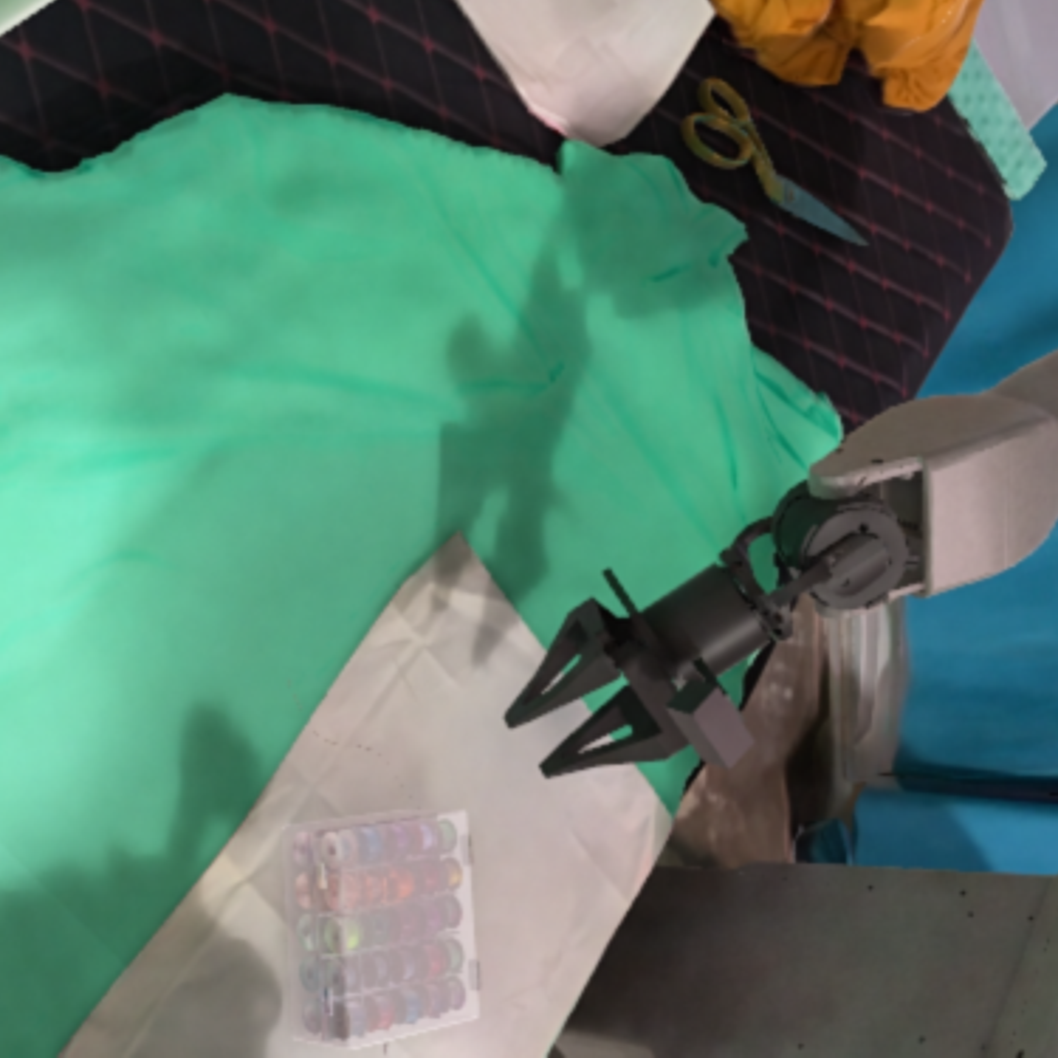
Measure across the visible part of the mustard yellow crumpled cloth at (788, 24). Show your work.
Real span ≈ 8.6 cm
Opposite edges: (720, 37), (826, 17)
Span in the image = sqrt((826 - 720)^2 + (37 - 17)^2) = 108 px
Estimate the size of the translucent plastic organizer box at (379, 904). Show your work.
Real span ≈ 12.5 cm
Opposite edges: (375, 812), (387, 1041)
Span in the image = sqrt((387 - 375)^2 + (1041 - 812)^2) = 229 px
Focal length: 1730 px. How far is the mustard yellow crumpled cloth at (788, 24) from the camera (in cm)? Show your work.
Distance from the camera = focal length * real span / span in the image = 1730 * 8.6 / 108 = 137.8 cm
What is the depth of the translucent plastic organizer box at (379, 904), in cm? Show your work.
Distance from the camera = focal length * real span / span in the image = 1730 * 12.5 / 229 = 94.4 cm
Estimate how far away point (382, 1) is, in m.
1.12
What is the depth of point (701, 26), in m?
1.28
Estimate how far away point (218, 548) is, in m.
0.98
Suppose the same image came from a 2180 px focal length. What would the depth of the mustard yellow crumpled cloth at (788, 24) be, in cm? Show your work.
Distance from the camera = focal length * real span / span in the image = 2180 * 8.6 / 108 = 173.6 cm
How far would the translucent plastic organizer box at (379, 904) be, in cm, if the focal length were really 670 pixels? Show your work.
Distance from the camera = focal length * real span / span in the image = 670 * 12.5 / 229 = 36.6 cm
